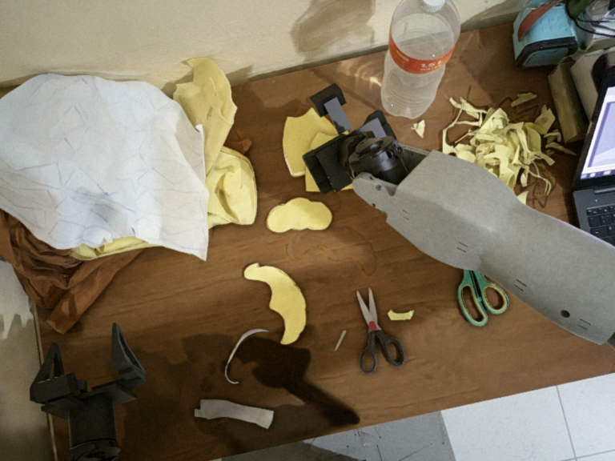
**Question:** Please compare the white sheet at (62, 183) and the black handled scissors at (373, 317) and say which is nearer to the camera. Reply in plain English.
**Answer:** Comparing how far the white sheet at (62, 183) and the black handled scissors at (373, 317) are from the camera, the nearer is the white sheet.

**Question:** How far do you reckon the black handled scissors at (373, 317) is from the yellow fabric at (207, 90) in cm? Reply in plain English.
**Answer:** Going straight from the black handled scissors at (373, 317) to the yellow fabric at (207, 90) covers 44.1 cm.

**Question:** Depth-wise, how much farther is the small blue pouch at (551, 29) than the clear water bottle at (419, 62) in cm? Reply in plain English.
**Answer:** The extra depth of the small blue pouch at (551, 29) over the clear water bottle at (419, 62) is 15.1 cm.

**Question:** If I'm looking through this camera, how far away is the yellow fabric at (207, 90) in cm? Reply in plain English.
**Answer:** The camera is separated from the yellow fabric at (207, 90) by 98.4 cm.

**Question:** depth of point (487, 163)
(in cm) Reply in plain English.
**Answer:** The scene depth at point (487, 163) is 100.7 cm.

**Question:** Depth to point (456, 103), please. (in cm) Reply in plain English.
**Answer:** Point (456, 103) lies at roughly 102.9 cm from the camera.

**Question:** Give me the depth of point (222, 101). (in cm) Reply in plain English.
**Answer:** Relative to the camera, point (222, 101) sits at a depth of 96.2 cm.

